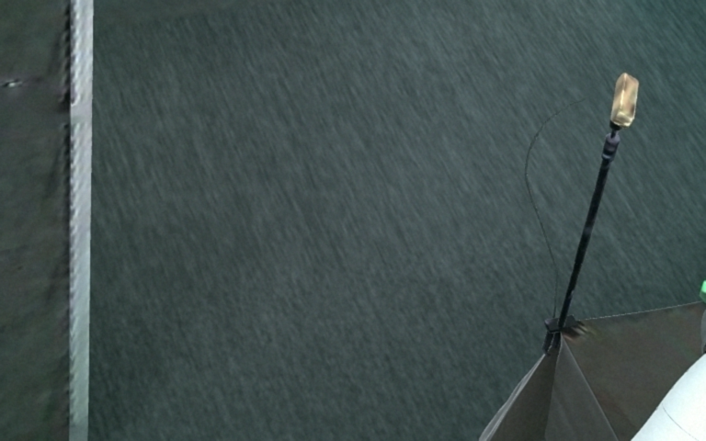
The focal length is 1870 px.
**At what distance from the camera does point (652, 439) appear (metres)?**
roughly 2.35 m

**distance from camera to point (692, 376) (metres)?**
roughly 2.34 m

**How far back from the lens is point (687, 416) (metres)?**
roughly 2.32 m

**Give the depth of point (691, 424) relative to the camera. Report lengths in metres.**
roughly 2.32 m

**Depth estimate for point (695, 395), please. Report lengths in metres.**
roughly 2.32 m

